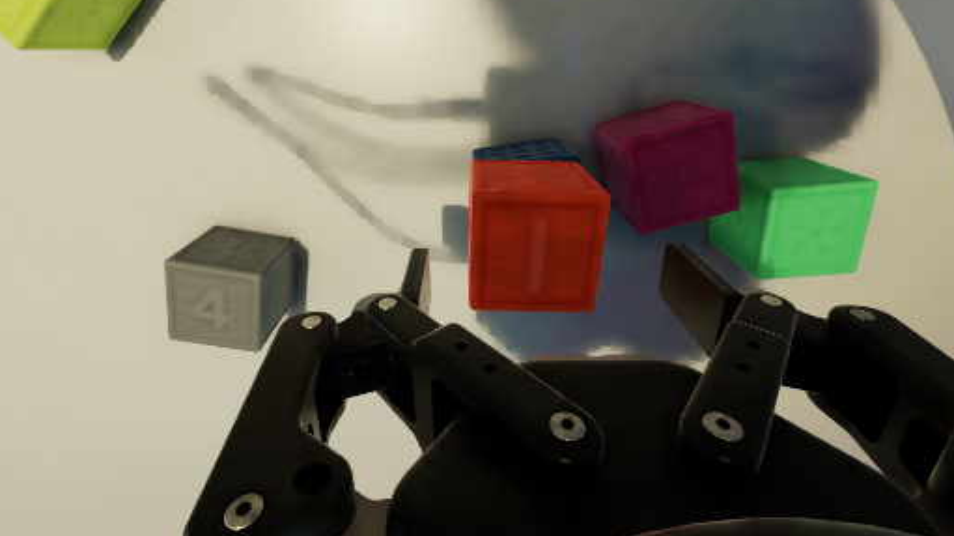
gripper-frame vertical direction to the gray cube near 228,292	down
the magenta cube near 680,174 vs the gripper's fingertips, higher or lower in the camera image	higher
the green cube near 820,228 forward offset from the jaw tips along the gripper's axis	5.7 centimetres
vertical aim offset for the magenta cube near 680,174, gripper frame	up by 1.6 centimetres
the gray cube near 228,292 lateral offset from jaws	left by 16.3 centimetres
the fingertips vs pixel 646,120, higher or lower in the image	lower
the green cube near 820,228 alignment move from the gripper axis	right by 15.9 centimetres and down by 1.3 centimetres
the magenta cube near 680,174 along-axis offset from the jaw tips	5.7 centimetres
